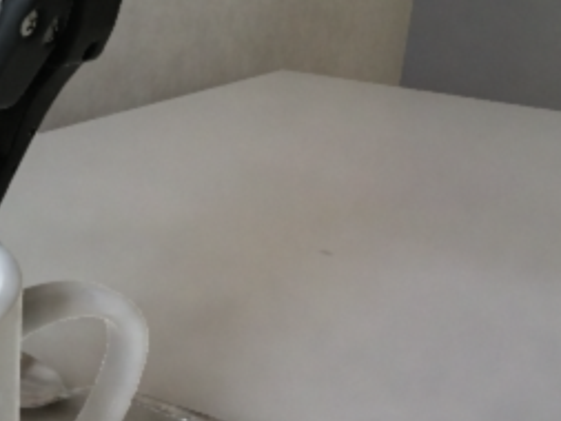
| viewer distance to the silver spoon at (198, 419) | 25 cm. |
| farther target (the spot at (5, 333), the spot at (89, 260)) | The spot at (89, 260). |
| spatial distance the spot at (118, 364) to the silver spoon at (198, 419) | 6 cm. |
